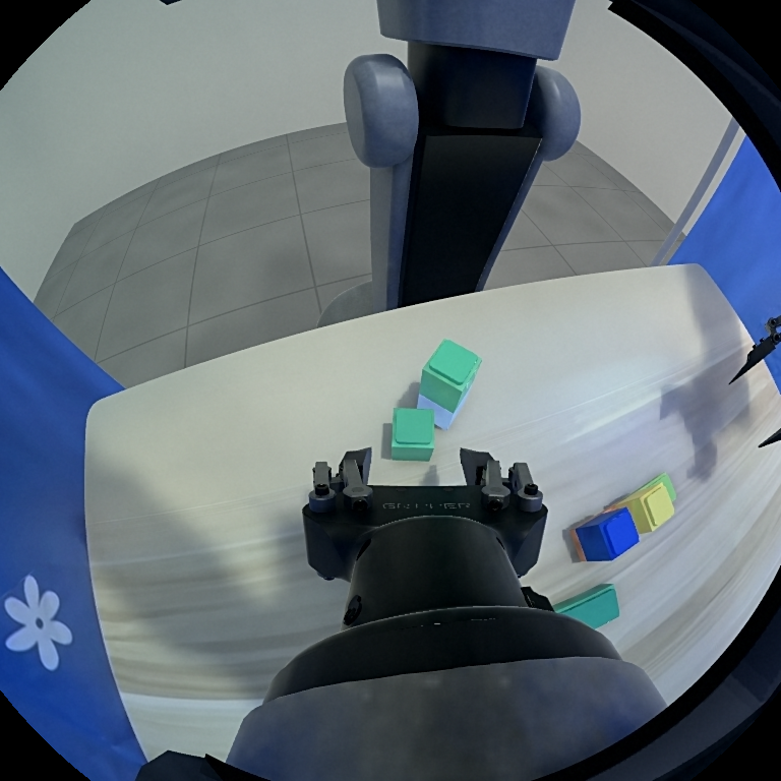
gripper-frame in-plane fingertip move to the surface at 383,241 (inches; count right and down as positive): (-1.4, -9.2)
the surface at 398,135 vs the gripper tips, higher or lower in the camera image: higher
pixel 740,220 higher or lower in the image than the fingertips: higher
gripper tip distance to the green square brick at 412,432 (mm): 17
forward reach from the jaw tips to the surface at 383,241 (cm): 28.0
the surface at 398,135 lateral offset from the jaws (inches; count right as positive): -0.5
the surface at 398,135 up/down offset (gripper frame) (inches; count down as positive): -11.2
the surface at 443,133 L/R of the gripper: right
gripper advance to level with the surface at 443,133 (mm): 85
